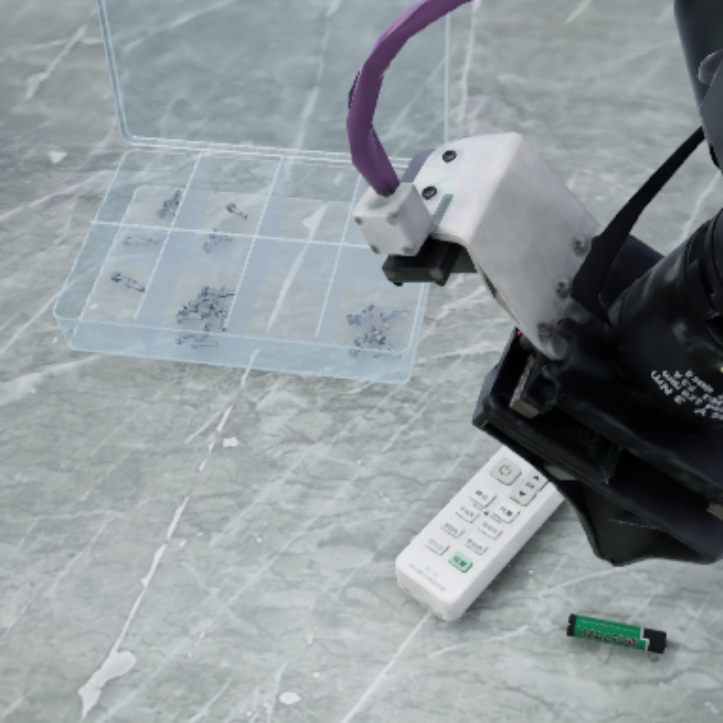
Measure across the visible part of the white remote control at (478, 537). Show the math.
True span ≈ 3.9 cm
Edges: (445, 506), (506, 564)
Span in the image = √((506 - 445)² + (564 - 506)²) = 84 px
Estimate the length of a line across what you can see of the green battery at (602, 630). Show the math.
True span ≈ 4.5 cm
Edges: (566, 623), (668, 644)
Span in the image = √((668 - 566)² + (644 - 623)²) = 104 px
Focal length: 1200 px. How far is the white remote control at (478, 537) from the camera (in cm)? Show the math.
Distance from the camera = focal length · true span / span in the image = 1200 · 3.9 / 84 = 55.7 cm
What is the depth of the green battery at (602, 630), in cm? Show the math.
Distance from the camera = focal length · true span / span in the image = 1200 · 4.5 / 104 = 51.9 cm
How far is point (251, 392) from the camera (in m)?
0.634
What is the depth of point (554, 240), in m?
0.407
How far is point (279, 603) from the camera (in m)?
0.555
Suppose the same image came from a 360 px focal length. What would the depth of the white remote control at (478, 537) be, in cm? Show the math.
Distance from the camera = focal length · true span / span in the image = 360 · 3.9 / 84 = 16.7 cm
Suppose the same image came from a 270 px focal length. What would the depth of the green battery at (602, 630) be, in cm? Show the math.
Distance from the camera = focal length · true span / span in the image = 270 · 4.5 / 104 = 11.7 cm
